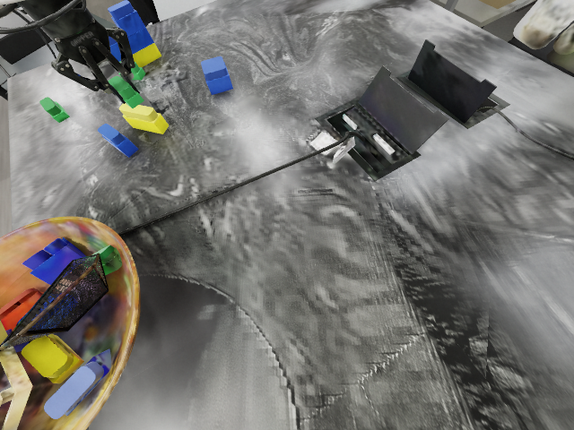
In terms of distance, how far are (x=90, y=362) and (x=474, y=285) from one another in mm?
603

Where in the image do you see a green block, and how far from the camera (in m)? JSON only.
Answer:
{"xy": [134, 101], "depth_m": 0.455}

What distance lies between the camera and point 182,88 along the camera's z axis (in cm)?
62.0

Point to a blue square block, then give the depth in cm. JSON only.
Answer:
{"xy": [214, 81], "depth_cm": 56.8}

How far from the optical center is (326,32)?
2.224 ft

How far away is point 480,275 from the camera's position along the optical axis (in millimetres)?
367

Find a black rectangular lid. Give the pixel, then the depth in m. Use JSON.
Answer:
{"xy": [400, 122], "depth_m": 0.478}

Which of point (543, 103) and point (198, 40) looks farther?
point (198, 40)

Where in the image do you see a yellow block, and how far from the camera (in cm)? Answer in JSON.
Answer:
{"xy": [141, 117], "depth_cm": 51.8}

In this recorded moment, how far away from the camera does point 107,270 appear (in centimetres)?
36.0

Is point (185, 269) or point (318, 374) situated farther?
point (185, 269)

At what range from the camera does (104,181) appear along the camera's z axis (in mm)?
505

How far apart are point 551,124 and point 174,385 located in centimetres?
90.8

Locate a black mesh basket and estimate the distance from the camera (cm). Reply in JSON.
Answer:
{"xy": [30, 316], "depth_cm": 30.0}

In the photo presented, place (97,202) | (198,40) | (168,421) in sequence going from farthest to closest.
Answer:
1. (198,40)
2. (97,202)
3. (168,421)

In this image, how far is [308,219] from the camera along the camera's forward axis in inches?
16.90

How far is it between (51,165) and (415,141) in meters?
0.870

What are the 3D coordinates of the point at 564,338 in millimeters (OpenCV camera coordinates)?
(418, 186, 324)

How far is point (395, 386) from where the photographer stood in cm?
31.5

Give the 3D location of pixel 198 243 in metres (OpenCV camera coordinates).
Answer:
(-0.175, 0.056, 0.426)

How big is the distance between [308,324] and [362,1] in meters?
1.014

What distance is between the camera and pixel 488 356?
32.2cm
